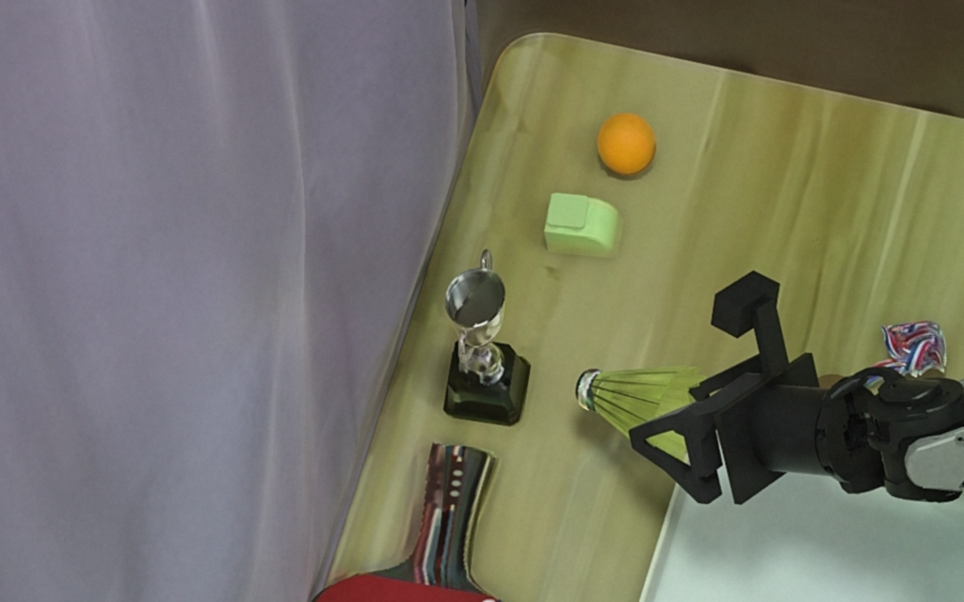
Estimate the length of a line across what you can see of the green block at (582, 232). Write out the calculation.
Actual size ~ 4.3 cm
Endpoints: (580, 254), (586, 196)
Size in the image = sqrt((586 - 580)**2 + (254 - 196)**2) = 58 px
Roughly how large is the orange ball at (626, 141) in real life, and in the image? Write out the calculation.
Actual size ~ 4.6 cm
Endpoints: (626, 112), (626, 174)
Size in the image = 174 - 112 = 62 px
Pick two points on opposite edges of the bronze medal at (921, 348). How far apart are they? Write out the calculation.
Actual size ~ 4.2 cm
Endpoints: (886, 348), (946, 348)
Size in the image = 946 - 886 = 60 px
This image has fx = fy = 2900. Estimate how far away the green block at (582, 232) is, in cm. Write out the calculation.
Depth = focal length * actual size / size in the image = 2900 * 4.3 / 58 = 215.0 cm
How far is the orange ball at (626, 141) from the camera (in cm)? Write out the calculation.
Depth = focal length * actual size / size in the image = 2900 * 4.6 / 62 = 215.2 cm
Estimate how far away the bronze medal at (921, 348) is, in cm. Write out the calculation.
Depth = focal length * actual size / size in the image = 2900 * 4.2 / 60 = 203.0 cm
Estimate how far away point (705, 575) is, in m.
2.011
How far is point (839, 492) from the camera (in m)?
2.036
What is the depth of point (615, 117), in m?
2.158
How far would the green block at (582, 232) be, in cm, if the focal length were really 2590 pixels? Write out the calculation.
Depth = focal length * actual size / size in the image = 2590 * 4.3 / 58 = 192.0 cm
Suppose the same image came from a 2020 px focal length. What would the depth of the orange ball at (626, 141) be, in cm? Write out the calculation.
Depth = focal length * actual size / size in the image = 2020 * 4.6 / 62 = 149.9 cm
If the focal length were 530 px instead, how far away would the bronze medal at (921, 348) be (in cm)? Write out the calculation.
Depth = focal length * actual size / size in the image = 530 * 4.2 / 60 = 37.1 cm
